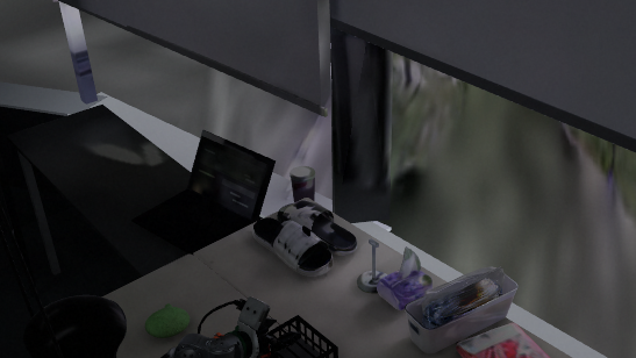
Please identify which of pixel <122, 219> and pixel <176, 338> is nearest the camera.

pixel <176, 338>

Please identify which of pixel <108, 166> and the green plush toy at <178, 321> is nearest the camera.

green plush toy at <178, 321>

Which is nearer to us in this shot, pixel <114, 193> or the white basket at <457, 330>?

white basket at <457, 330>

